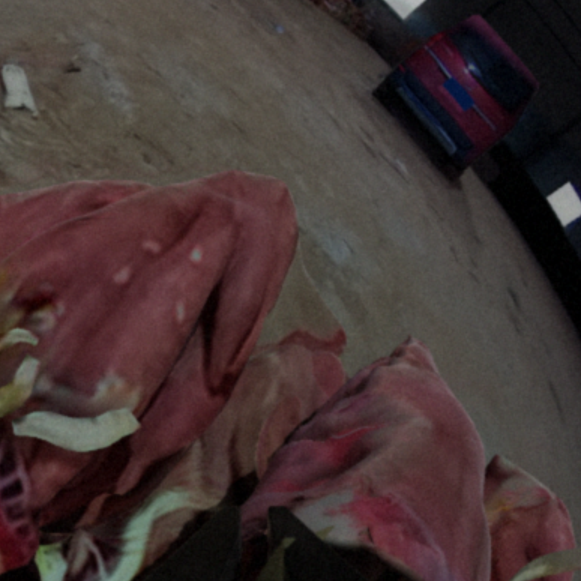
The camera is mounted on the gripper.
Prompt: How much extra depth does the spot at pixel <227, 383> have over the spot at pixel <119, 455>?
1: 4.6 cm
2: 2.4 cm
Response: 1

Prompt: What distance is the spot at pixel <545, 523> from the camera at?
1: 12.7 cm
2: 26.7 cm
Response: 2

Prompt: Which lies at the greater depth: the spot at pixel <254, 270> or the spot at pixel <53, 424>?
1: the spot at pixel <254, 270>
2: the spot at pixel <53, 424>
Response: 1

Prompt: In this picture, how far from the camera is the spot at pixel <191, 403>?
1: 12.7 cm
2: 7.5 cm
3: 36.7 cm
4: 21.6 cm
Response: 4

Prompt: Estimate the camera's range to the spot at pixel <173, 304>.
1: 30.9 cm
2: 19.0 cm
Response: 2

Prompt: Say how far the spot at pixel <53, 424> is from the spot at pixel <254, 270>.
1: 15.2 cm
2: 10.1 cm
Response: 1

